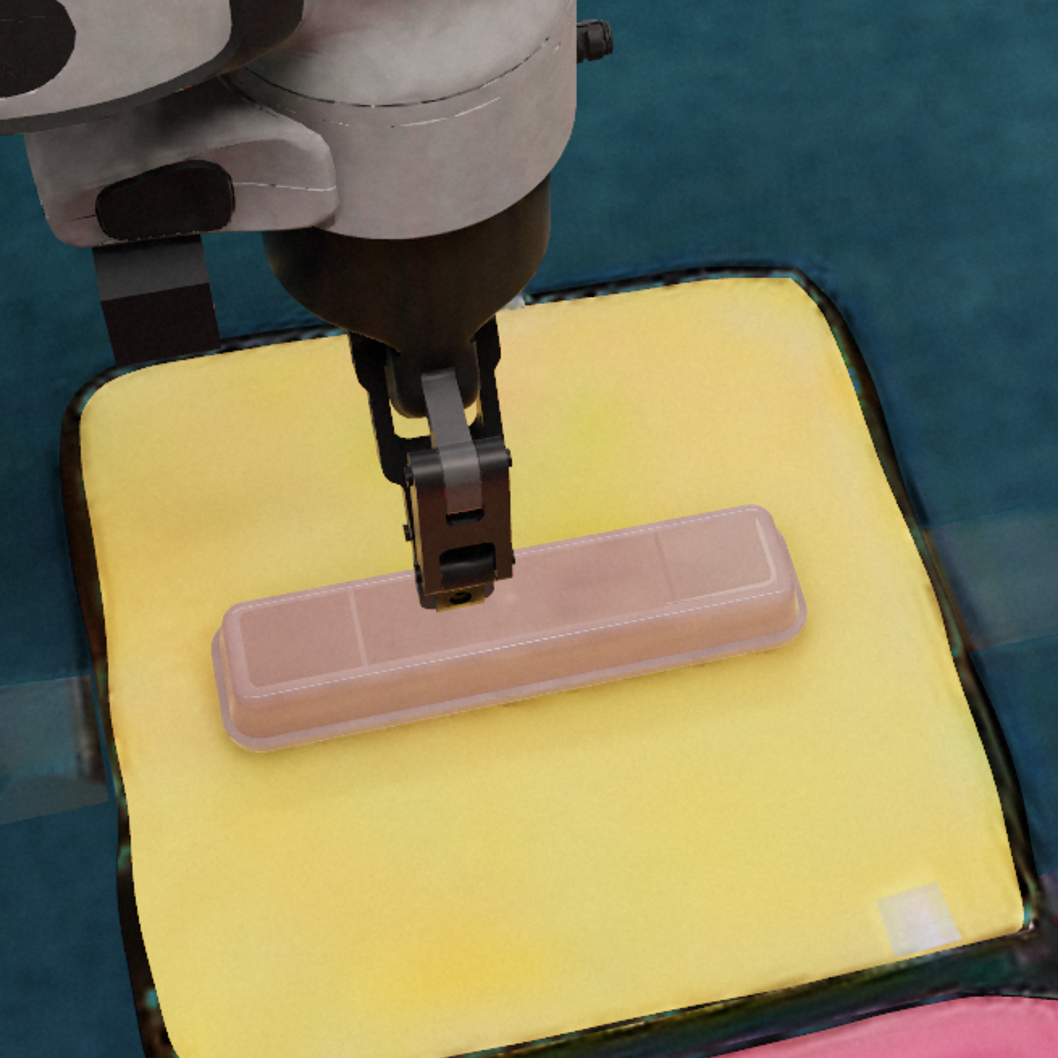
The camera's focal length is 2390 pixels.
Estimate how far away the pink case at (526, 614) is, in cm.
80.2
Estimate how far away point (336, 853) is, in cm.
77.8
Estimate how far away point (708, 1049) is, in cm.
74.5
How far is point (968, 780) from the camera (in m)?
0.804
